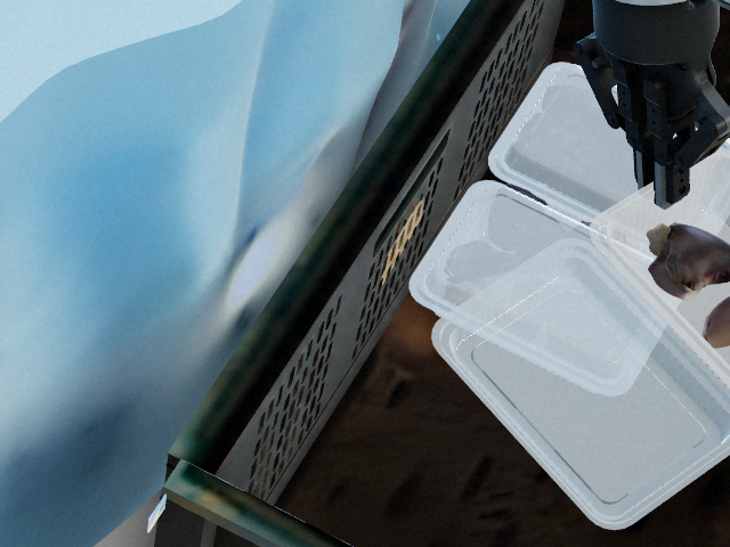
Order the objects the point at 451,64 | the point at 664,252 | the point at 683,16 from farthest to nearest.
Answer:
the point at 451,64 > the point at 664,252 > the point at 683,16

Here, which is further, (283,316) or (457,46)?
(457,46)

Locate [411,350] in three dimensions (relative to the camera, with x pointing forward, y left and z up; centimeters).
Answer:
(218.1, -3.3, -5.4)

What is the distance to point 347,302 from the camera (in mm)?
2010

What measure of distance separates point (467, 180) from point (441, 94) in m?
0.179

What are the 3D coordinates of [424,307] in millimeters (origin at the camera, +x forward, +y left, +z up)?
(2203, -43, -24)

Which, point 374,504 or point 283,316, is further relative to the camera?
point 374,504

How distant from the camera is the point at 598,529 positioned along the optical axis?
2.115 metres

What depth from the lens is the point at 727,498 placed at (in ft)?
7.024

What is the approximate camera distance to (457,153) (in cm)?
213.9

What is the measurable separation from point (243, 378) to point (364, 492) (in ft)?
0.753

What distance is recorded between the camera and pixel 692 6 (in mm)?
1804

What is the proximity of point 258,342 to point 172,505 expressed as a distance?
0.126 metres

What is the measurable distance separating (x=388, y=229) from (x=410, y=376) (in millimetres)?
164

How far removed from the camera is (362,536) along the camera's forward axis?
2090 mm

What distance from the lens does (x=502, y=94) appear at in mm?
2197

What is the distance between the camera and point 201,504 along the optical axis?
1.848 m
